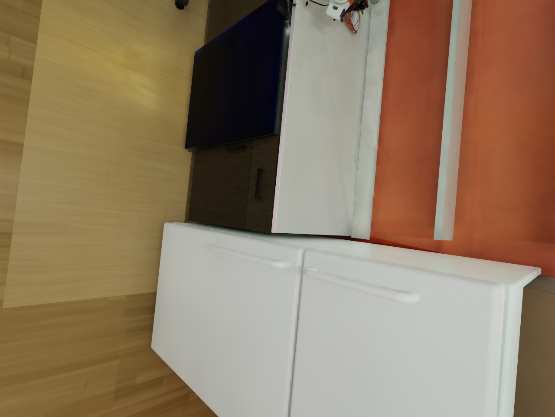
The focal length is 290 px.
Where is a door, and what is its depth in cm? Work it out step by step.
Pixel: (231, 168)
Edge pixels: (216, 225), (224, 146)
Span in pixels = √((224 - 216)² + (225 - 146)²) = 79 px
True span ≈ 42.0 cm
Depth = focal length × true span / span in pixels = 290 × 42.0 / 79 = 154.2 cm
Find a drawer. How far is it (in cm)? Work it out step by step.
Pixel: (262, 147)
Edge pixels: (258, 231), (266, 137)
Span in pixels = √((266 - 258)² + (231 - 137)²) = 94 px
True span ≈ 41.9 cm
Depth = focal length × true span / span in pixels = 290 × 41.9 / 94 = 129.3 cm
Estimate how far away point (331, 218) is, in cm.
148.1
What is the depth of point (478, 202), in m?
1.223
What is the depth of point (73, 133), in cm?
141.1
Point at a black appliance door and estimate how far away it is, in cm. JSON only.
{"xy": [223, 66], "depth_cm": 150.9}
